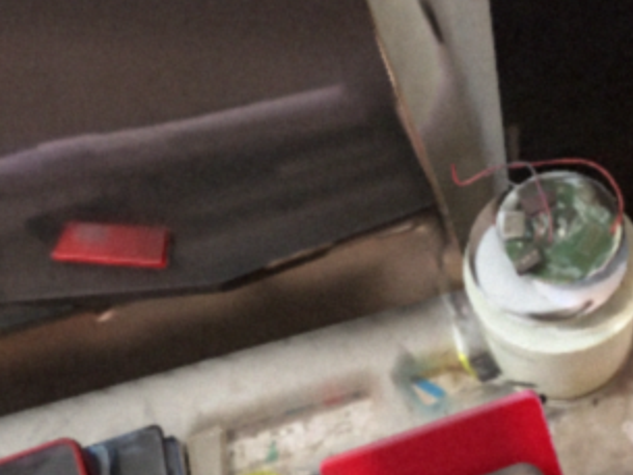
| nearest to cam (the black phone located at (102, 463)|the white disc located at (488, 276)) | The white disc. |
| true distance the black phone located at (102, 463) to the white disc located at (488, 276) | 24.0 centimetres. |
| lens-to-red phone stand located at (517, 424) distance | 34.6 centimetres. |
